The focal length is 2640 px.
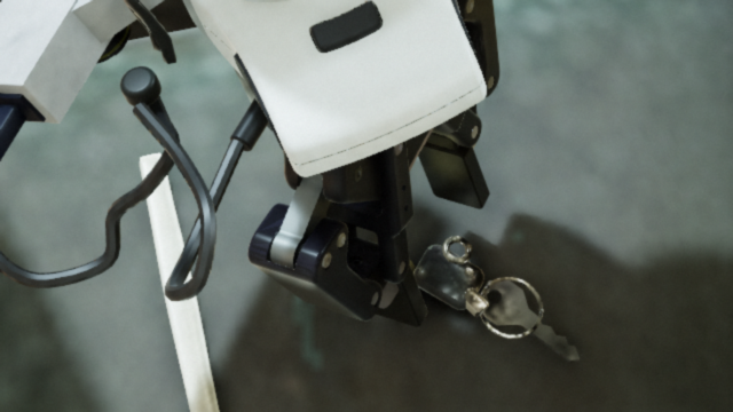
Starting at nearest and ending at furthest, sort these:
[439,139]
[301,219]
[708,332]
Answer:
[301,219], [439,139], [708,332]

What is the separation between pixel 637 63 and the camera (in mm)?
1081

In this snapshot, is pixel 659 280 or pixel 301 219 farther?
pixel 659 280

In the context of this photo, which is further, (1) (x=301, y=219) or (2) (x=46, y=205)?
(2) (x=46, y=205)

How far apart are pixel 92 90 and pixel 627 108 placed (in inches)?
8.48

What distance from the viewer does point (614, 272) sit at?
3.394 ft

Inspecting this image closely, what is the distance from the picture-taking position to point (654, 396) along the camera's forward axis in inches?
40.04

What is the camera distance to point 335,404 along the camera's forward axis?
991mm

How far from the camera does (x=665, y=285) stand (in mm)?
1038

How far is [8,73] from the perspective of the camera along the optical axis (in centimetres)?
85.3

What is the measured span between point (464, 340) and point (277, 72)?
0.245 m

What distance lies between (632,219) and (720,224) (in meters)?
0.038

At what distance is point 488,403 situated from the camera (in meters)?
1.000

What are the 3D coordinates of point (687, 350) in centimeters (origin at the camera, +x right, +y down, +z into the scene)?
(12.5, 5.6, 102.9)

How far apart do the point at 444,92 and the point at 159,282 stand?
252mm

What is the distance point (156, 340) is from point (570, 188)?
17.7cm

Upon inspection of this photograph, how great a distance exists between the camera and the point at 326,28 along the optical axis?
2.593ft

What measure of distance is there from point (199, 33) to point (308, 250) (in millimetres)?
208

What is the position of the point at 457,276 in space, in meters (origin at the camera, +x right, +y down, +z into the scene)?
(0.035, 0.027, 1.008)

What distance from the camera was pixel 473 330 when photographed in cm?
101.1

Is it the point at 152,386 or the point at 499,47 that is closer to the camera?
the point at 152,386

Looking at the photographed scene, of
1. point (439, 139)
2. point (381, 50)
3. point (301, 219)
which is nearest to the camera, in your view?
point (381, 50)

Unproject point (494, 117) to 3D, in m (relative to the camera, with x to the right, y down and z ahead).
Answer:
(0.051, -0.035, 1.053)
